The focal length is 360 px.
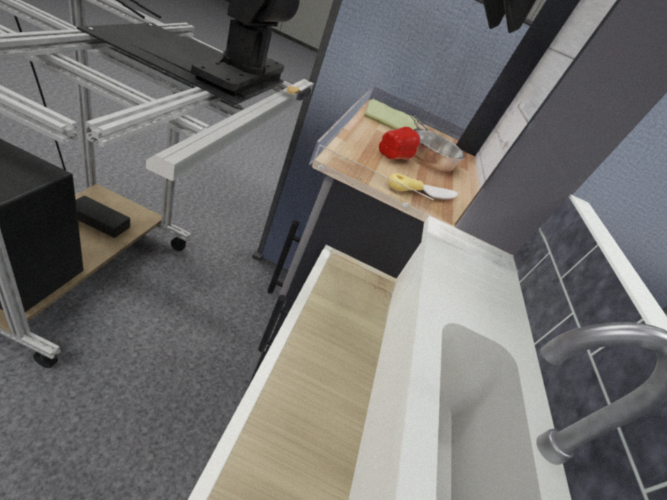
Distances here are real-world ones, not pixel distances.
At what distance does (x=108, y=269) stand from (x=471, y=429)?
0.949 meters

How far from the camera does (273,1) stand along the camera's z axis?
0.485 meters

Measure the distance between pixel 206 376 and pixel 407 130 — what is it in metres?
0.679

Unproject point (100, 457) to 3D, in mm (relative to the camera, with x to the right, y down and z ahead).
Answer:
(-424, 379, 639)

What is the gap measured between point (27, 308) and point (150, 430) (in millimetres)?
341

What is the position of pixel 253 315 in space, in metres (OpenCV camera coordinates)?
(-0.224, 0.183, 0.992)

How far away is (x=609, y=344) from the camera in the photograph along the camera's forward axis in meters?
0.190

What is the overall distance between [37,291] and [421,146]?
0.777 metres

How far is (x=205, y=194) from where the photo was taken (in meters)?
1.315

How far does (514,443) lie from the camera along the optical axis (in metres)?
0.271

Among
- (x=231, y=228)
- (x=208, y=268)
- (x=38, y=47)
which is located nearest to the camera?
(x=38, y=47)

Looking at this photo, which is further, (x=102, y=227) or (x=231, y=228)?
(x=231, y=228)

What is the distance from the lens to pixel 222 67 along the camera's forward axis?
1.753 ft

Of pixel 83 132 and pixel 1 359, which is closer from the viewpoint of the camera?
pixel 1 359

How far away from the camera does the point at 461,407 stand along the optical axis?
35.8 cm

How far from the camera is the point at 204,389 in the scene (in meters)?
0.796

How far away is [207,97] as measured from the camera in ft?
1.709
